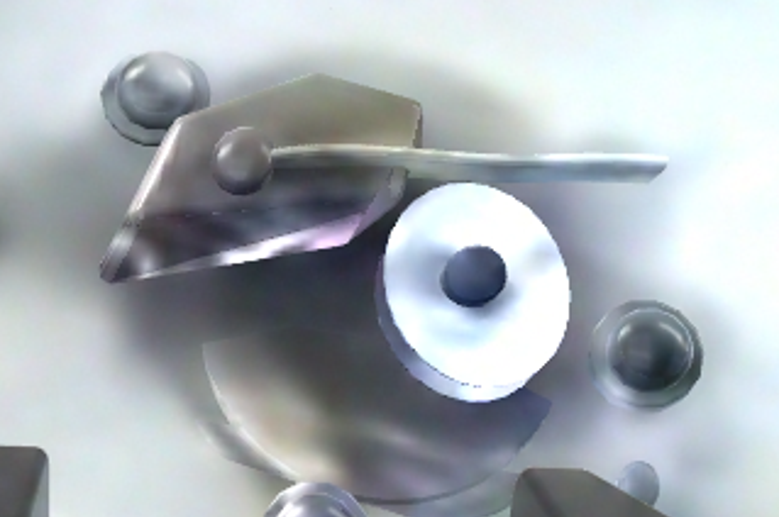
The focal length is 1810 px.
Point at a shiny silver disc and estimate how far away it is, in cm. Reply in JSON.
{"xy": [431, 332], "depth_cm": 17.5}
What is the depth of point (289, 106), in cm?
18.5
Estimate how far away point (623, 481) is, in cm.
18.5
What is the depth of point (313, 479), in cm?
18.8
